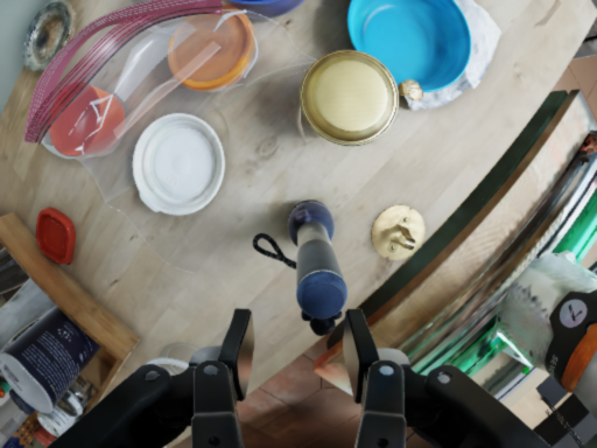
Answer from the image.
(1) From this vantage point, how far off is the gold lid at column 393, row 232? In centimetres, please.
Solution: 29.3
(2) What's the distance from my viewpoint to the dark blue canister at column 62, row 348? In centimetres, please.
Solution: 24.0
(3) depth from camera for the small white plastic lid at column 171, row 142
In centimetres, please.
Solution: 26.8
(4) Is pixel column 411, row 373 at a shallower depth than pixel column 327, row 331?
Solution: Yes.
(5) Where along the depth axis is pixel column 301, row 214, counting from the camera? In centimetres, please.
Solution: 24.4
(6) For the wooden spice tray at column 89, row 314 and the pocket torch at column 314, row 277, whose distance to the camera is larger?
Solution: wooden spice tray
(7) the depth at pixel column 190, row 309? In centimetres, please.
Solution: 32.2
